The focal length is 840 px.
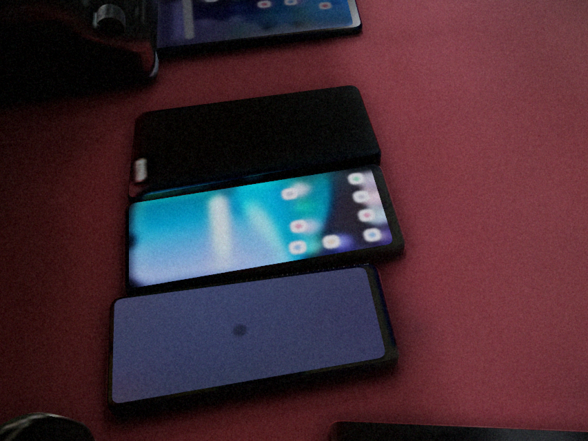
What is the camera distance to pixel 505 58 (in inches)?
24.37

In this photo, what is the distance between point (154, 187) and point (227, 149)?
0.055 meters

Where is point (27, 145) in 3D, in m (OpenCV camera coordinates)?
(-0.187, -0.053, 0.587)

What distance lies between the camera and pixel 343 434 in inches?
15.83

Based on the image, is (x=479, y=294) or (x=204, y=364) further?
(x=479, y=294)

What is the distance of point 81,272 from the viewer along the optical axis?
1.650ft

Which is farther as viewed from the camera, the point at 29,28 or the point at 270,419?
the point at 29,28

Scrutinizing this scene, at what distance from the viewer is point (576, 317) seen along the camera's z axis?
0.458 meters

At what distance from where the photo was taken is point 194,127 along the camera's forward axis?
22.44 inches

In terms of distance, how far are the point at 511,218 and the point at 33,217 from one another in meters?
0.302

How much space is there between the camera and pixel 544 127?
565mm

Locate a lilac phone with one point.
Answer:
(147, 355)

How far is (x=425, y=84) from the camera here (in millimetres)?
605

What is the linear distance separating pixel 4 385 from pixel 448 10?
436mm

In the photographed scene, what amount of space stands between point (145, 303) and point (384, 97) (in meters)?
0.237

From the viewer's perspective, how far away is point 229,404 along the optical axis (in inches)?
17.10

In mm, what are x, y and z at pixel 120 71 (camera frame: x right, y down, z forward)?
(-126, -109, 611)

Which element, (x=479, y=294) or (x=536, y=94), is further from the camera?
(x=536, y=94)

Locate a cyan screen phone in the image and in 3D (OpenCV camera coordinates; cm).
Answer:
(292, 209), at (-0.1, -0.7, 51.4)
